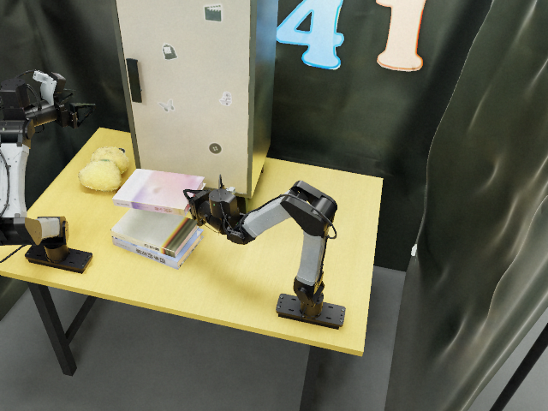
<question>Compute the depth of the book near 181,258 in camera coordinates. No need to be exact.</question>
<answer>1.7 m</answer>
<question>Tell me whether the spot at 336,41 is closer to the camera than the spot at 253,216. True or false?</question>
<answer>false</answer>
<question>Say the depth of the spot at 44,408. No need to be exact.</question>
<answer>2.1 m</answer>
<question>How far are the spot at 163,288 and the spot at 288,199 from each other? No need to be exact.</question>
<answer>0.6 m</answer>
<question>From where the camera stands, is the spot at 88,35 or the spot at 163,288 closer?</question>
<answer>the spot at 163,288</answer>
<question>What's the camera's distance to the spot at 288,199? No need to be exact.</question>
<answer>1.3 m</answer>
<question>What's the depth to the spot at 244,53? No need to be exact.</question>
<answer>1.4 m</answer>
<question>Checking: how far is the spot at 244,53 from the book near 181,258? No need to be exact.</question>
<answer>0.7 m</answer>
